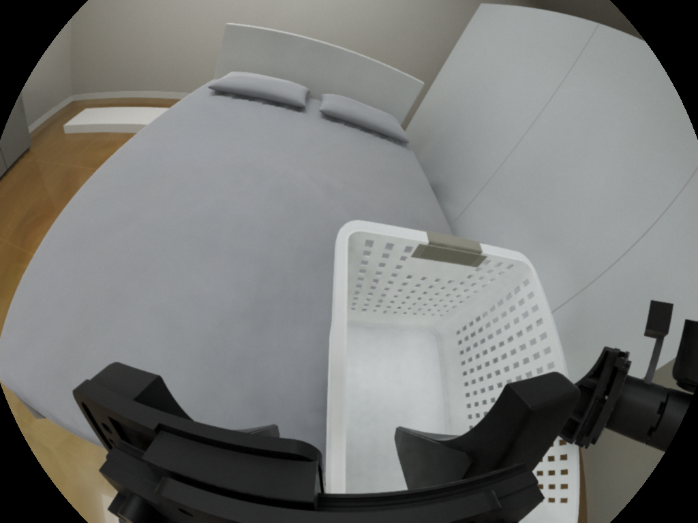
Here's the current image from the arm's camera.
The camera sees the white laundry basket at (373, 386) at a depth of 0.38 m.
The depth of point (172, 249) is 0.51 m.
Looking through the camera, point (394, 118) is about 1.56 m away.
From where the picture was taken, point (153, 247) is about 0.49 m away.
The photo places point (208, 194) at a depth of 0.66 m.
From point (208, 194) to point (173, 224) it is 0.15 m.
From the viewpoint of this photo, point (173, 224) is 0.55 m away.
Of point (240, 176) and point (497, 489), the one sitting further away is point (240, 176).
